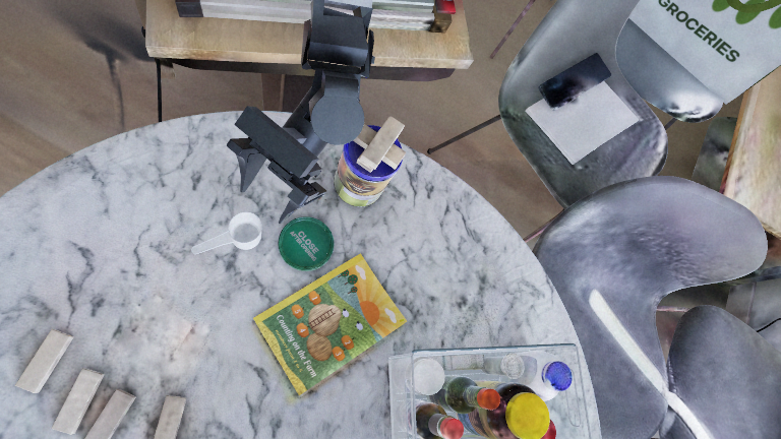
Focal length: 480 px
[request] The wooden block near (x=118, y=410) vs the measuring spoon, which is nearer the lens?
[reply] wooden block
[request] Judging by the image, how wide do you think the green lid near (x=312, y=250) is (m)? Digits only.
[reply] 0.09
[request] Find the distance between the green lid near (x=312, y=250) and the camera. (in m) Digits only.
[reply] 0.76
